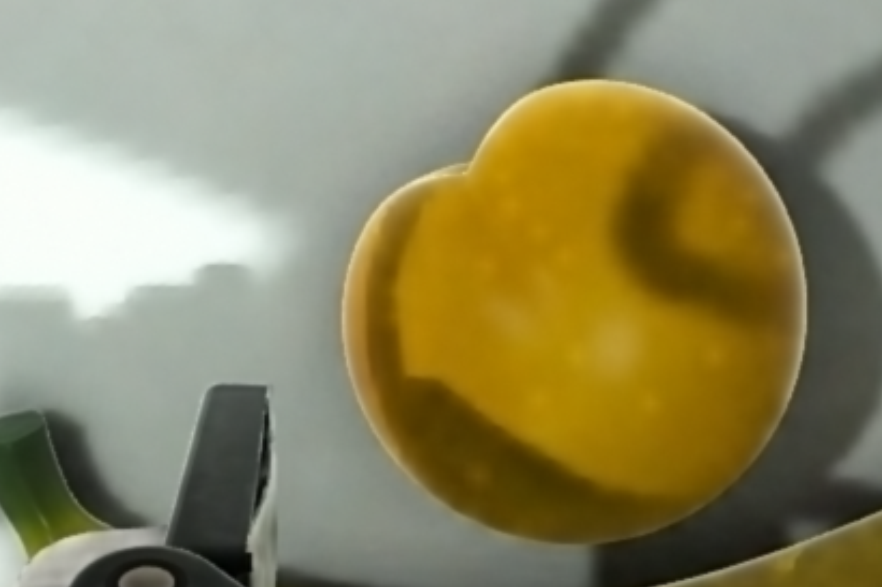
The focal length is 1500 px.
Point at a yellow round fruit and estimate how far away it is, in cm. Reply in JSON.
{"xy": [504, 340], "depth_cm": 17.8}
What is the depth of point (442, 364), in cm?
18.2
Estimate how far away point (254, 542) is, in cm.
12.1
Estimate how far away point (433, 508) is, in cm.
23.9
